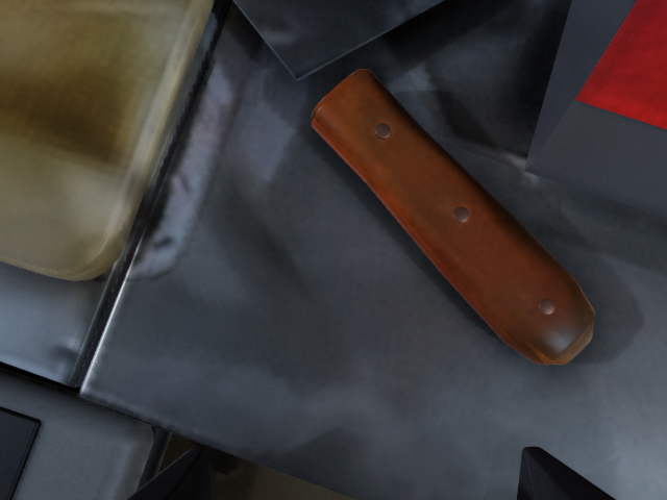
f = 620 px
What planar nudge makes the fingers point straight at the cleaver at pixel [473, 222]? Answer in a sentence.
Correction is 3.9 cm to the right and 1.3 cm up.

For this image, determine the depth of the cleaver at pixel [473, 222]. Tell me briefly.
Close to 20.4 cm.

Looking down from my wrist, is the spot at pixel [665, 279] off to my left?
nope

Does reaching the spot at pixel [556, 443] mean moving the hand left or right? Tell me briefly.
Right for the spot at pixel [556, 443].

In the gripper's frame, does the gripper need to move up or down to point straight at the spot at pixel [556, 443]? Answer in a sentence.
In the gripper's own frame, the vertical direction toward the spot at pixel [556, 443] is down.

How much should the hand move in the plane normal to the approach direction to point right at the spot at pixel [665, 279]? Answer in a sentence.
To center the spot at pixel [665, 279] on the tool axis, the gripper moves 11.3 cm to the right and 1.3 cm down.

